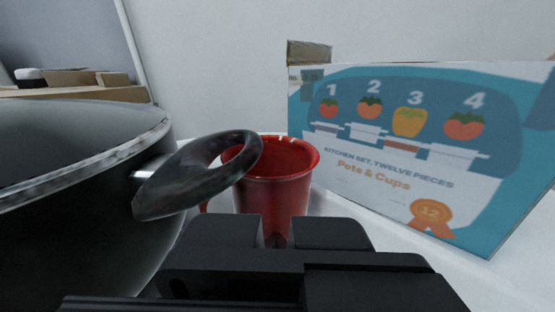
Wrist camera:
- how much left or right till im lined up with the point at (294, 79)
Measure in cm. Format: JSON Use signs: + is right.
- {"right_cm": 2.1}
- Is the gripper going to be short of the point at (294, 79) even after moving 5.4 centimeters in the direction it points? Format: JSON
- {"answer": true}
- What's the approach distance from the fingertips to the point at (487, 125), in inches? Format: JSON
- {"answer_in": 0.9}
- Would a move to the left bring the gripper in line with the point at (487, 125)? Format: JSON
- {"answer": false}
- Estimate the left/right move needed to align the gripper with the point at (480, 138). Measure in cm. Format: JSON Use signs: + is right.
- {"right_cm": 15.9}
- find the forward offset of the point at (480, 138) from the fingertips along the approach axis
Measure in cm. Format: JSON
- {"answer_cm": 2.3}
